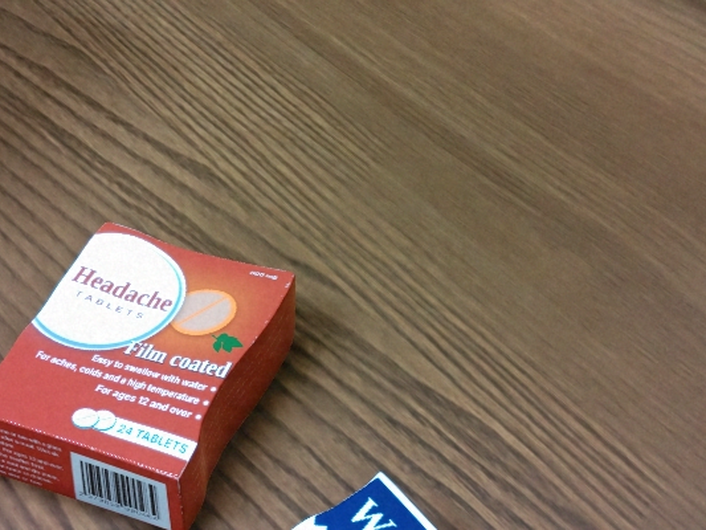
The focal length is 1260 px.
the spot at <258, 296> camera distance: 40 centimetres
depth of the spot at <482, 233>: 47 centimetres
line length the spot at <619, 196> to the spot at <578, 138>: 4 centimetres
estimated depth of the spot at <619, 196>: 49 centimetres
distance from camera to the spot at <578, 138>: 51 centimetres
depth of the spot at <564, 490>: 39 centimetres
the spot at <564, 490> → the spot at <665, 127> length: 20 centimetres
the spot at <665, 127> observed depth: 52 centimetres
